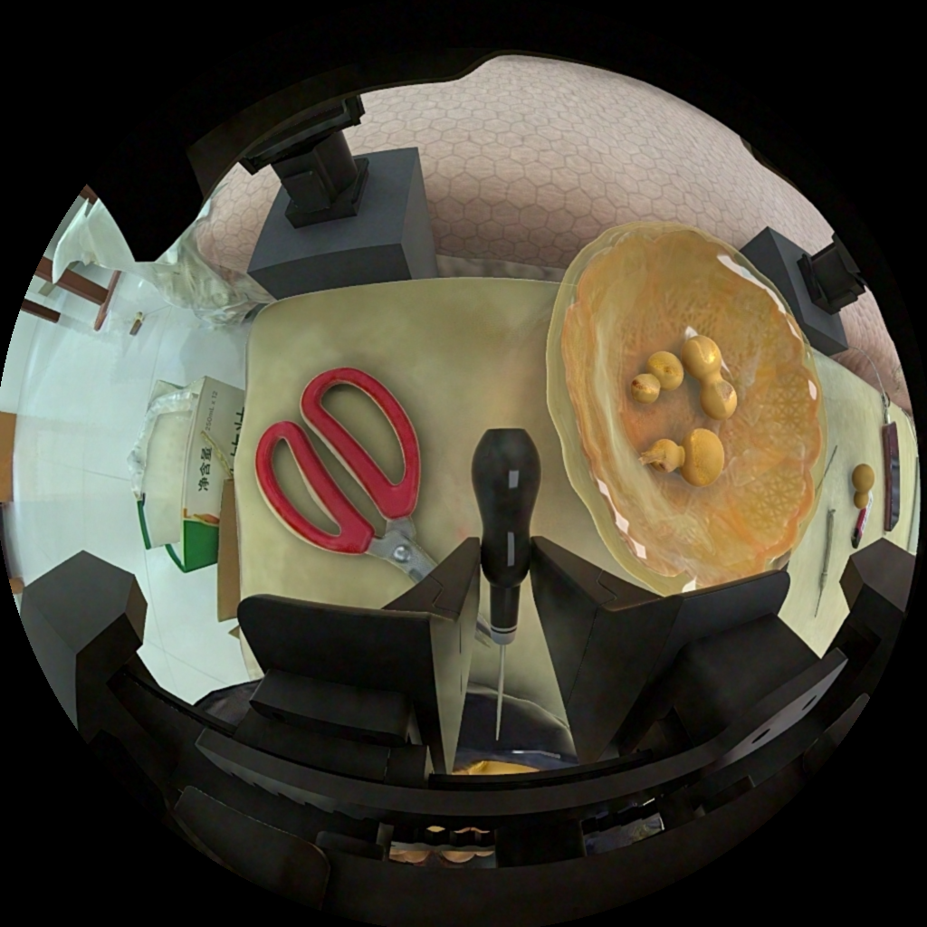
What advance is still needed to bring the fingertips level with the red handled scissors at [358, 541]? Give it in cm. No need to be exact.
About 6 centimetres along the axis.
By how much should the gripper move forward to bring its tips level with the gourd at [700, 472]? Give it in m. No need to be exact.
Approx. 0.05 metres.
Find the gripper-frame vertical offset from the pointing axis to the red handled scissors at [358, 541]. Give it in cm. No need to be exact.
It's 3 centimetres down in the gripper's frame.
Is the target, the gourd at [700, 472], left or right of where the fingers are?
From what I can see, right.
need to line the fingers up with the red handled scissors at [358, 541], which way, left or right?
I'd say left.
